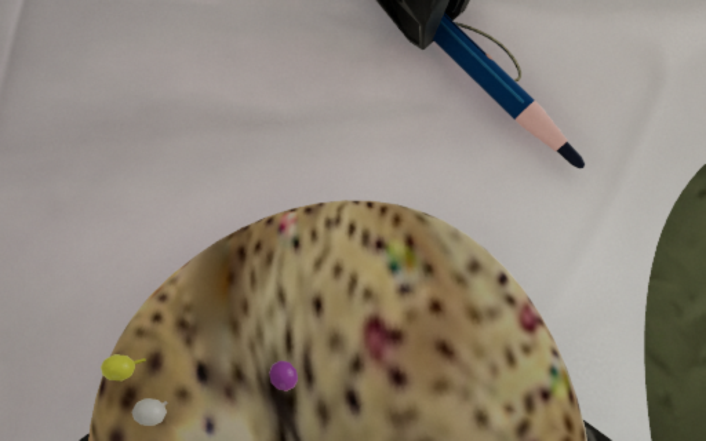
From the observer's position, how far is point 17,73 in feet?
0.45

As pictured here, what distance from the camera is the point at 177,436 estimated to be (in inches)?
2.68

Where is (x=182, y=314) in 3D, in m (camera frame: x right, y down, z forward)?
(-0.025, 0.014, 0.072)

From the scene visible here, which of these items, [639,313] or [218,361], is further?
[639,313]

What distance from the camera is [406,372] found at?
0.224 feet

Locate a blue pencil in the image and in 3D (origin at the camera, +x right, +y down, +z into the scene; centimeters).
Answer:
[495, 86], at (3.7, -3.5, 12.8)

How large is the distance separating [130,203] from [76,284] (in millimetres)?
25

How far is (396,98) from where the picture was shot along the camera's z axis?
13.6 cm

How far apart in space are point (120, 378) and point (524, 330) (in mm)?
57

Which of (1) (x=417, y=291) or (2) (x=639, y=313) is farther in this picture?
(2) (x=639, y=313)

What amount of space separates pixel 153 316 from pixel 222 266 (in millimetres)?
13

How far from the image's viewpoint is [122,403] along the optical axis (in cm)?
7.0

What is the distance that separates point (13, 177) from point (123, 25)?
52 millimetres

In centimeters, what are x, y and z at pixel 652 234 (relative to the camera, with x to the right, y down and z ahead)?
(7.9, 0.4, 12.9)

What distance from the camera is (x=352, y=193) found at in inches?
5.13

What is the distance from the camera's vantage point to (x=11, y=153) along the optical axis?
13.2cm

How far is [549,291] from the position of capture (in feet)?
0.41

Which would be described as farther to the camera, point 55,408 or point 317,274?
point 55,408
